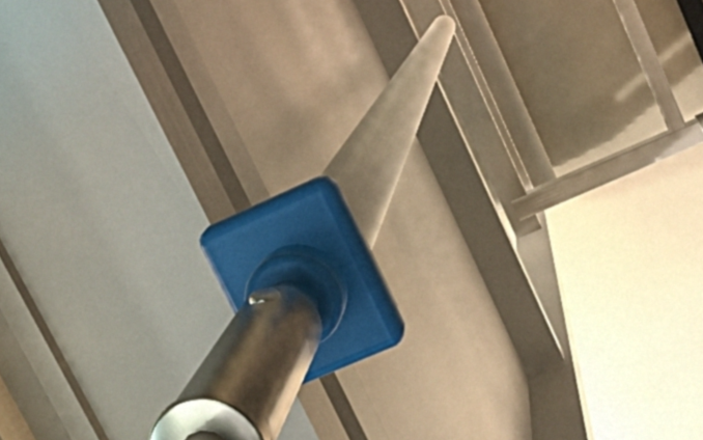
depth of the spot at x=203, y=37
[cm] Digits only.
65.0

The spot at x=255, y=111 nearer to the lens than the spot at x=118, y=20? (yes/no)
No.

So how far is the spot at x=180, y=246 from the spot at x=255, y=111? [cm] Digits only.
35.9

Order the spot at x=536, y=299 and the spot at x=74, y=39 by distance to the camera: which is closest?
spot at x=74, y=39

